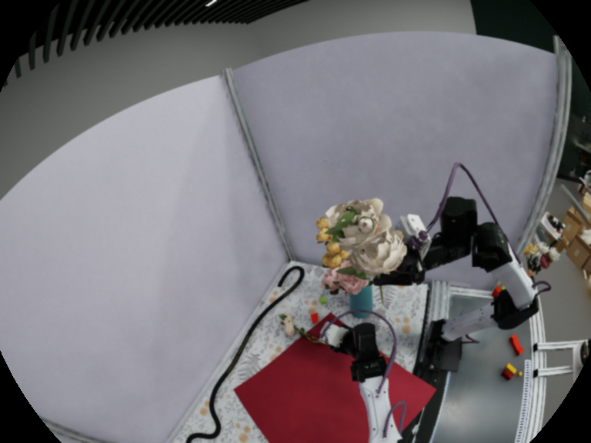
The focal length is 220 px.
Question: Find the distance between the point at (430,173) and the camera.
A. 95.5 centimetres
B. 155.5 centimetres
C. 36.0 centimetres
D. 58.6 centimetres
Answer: D

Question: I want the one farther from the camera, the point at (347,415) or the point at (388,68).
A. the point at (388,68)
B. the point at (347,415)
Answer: B

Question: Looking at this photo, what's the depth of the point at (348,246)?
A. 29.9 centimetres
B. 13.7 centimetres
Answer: A

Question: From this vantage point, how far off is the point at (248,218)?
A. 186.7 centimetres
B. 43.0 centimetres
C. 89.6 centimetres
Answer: C

